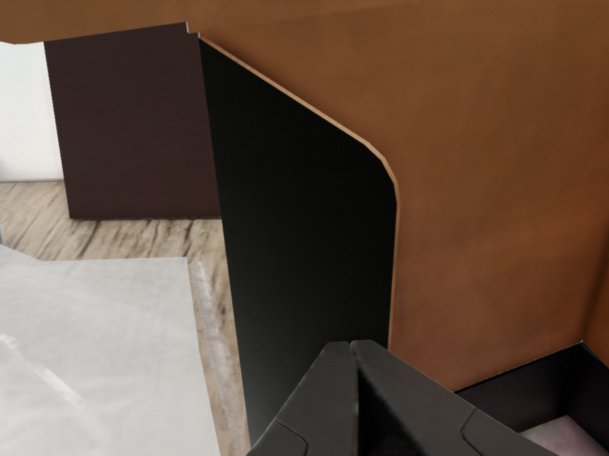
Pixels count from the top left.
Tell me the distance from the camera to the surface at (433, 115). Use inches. 6.2
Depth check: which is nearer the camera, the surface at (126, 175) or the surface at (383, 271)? surface at (383, 271)
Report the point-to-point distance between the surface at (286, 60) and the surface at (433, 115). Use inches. 1.9
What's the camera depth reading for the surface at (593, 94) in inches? 7.1
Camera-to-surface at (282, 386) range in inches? 6.5
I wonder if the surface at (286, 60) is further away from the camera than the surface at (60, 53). no
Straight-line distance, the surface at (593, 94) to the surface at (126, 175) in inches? 13.5
